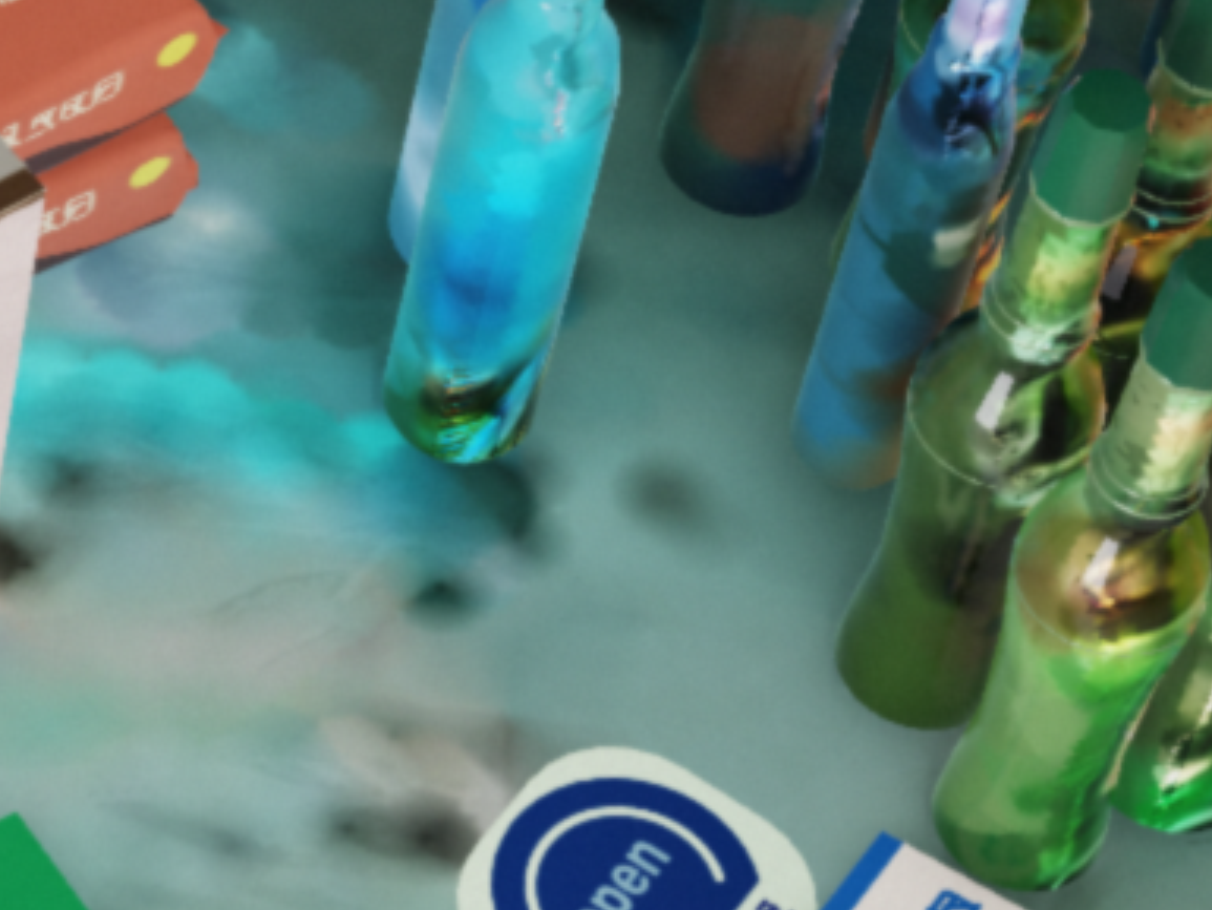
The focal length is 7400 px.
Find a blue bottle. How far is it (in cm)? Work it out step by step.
Position in the image: (945, 124)
Opposite edges: (846, 236), (972, 274)
Span in pixels = sqrt((972 - 846)^2 + (274 - 236)^2) = 132 px
Actual span ≈ 3.4 cm
Depth = focal length * actual span / span in pixels = 7400 * 3.4 / 132 = 190.6 cm
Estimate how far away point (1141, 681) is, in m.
1.839
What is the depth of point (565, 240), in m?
1.908
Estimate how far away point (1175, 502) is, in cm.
179.2
